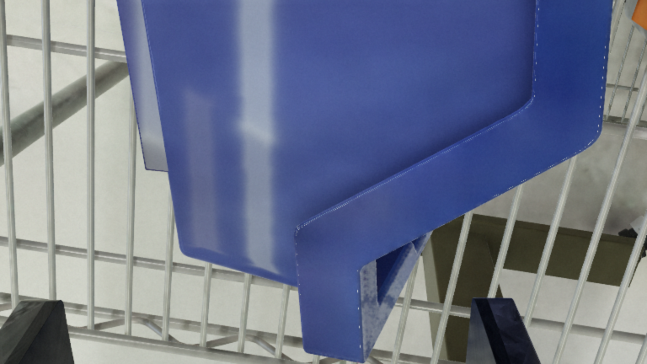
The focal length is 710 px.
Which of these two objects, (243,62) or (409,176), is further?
(243,62)

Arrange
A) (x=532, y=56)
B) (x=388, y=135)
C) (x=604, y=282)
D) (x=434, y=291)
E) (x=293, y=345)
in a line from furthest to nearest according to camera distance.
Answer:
(x=604, y=282) > (x=434, y=291) > (x=293, y=345) > (x=388, y=135) > (x=532, y=56)

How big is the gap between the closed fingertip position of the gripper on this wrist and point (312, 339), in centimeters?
5.6

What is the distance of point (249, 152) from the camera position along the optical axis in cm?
20.5

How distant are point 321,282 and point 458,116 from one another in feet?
0.190

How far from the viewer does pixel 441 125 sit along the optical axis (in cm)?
17.6

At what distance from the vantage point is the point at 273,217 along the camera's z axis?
21.0 centimetres

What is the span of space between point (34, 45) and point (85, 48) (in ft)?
0.076

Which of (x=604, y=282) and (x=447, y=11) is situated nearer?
(x=447, y=11)

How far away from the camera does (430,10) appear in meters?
0.167

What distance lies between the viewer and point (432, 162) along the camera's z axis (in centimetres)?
16.8

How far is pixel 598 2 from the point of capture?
0.142 metres

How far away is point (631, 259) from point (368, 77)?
0.210 metres

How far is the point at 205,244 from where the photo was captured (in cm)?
22.6

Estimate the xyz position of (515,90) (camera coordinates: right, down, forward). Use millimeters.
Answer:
(45, -21, 165)

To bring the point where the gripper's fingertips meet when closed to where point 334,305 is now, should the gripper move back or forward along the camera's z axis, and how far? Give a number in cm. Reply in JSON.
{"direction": "forward", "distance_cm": 4.6}

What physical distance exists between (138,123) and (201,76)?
0.100 ft

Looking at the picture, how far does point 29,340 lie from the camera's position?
121 mm

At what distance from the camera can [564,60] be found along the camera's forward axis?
0.486 ft

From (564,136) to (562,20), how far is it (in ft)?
0.083

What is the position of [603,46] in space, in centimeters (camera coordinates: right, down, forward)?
(5.7, -2.8, 14.4)

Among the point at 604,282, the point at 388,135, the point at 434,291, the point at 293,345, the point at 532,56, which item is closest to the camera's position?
the point at 532,56

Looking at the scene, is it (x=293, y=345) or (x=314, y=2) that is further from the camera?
(x=293, y=345)

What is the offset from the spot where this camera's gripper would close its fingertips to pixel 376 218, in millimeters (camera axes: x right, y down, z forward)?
(24, -18, 31)

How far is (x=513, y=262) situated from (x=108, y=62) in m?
0.622

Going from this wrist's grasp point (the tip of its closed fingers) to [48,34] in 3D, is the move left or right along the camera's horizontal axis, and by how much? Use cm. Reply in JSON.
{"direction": "left", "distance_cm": 11.1}

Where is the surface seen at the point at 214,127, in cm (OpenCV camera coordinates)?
(-3.2, -1.6, 20.7)
